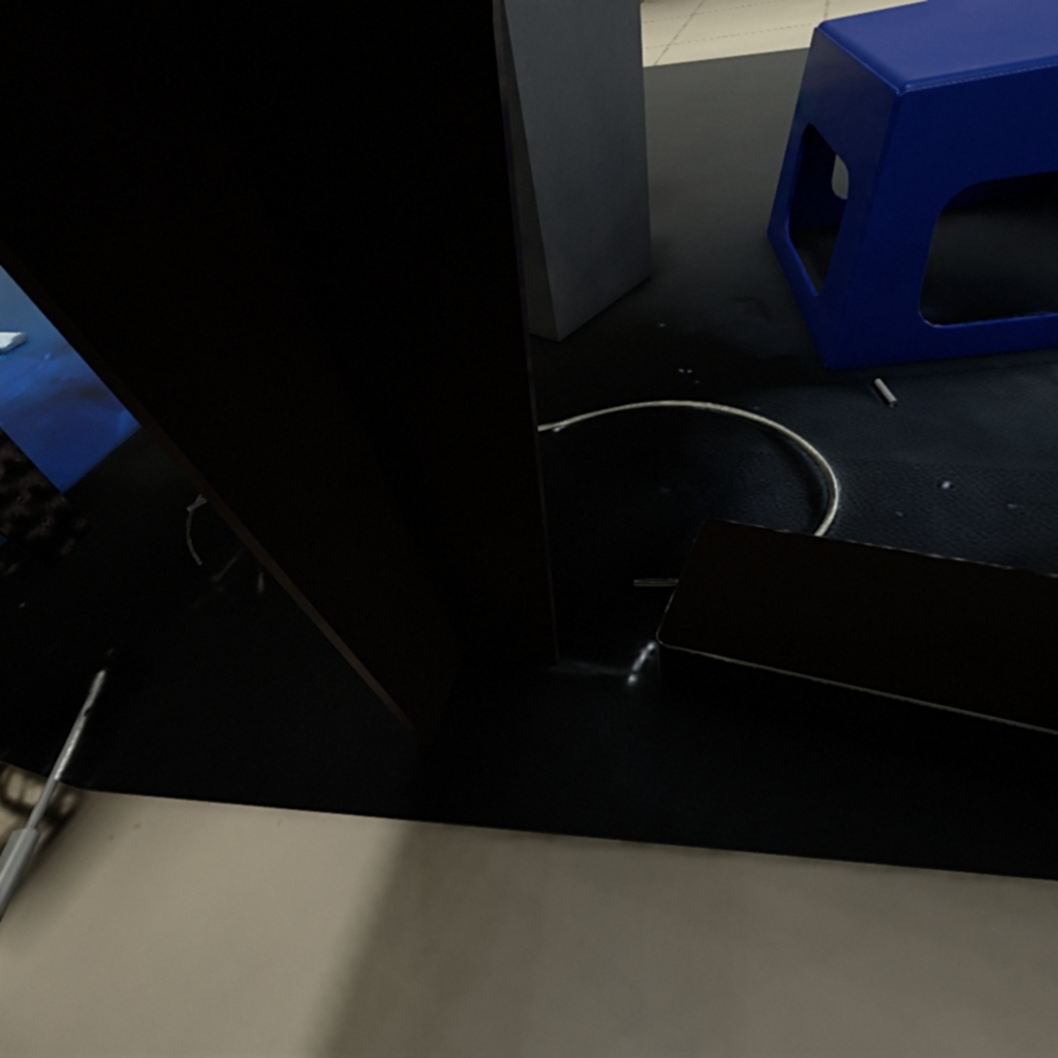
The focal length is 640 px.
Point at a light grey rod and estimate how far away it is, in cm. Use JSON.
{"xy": [17, 844], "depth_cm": 31.8}
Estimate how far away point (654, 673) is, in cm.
32.7
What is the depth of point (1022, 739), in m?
0.248
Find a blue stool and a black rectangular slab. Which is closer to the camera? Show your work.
Blue stool: at (927, 91), depth ≈ 36.5 cm
Black rectangular slab: at (958, 633), depth ≈ 27.3 cm
Comparison: 27.3 < 36.5
Answer: black rectangular slab
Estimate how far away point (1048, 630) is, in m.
0.266
